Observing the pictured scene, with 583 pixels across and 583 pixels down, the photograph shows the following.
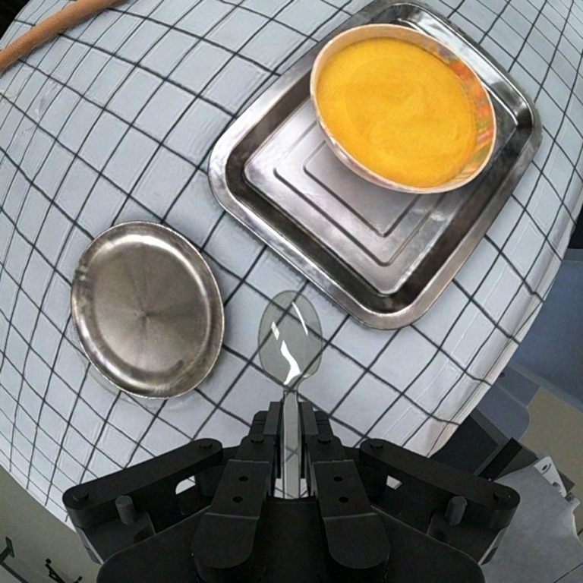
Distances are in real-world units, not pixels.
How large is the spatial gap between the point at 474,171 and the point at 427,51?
0.09 meters

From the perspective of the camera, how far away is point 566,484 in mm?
226

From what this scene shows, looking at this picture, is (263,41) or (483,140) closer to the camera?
(483,140)

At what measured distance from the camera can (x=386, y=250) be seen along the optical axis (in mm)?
207

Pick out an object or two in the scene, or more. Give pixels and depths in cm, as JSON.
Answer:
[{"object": "brown cylindrical stick", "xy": [96, 8], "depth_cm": 16.4}, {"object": "silver metal plate", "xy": [162, 334], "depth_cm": 21.8}]

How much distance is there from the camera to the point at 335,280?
0.20 meters

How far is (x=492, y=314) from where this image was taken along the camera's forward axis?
0.21 meters

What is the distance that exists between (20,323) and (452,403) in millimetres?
421

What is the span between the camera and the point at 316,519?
60 millimetres

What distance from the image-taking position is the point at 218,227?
8.12 inches

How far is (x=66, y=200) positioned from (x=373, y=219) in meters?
0.26

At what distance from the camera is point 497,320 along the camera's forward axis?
0.702 feet

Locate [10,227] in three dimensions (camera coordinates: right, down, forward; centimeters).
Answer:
(-28.4, -6.5, 20.8)

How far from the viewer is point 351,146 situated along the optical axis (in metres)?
0.15

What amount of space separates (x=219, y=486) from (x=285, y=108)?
217mm

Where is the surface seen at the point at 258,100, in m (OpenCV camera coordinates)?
(-0.023, -0.131, 0.179)

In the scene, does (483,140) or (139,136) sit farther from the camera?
(139,136)

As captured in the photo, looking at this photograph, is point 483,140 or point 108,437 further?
point 108,437
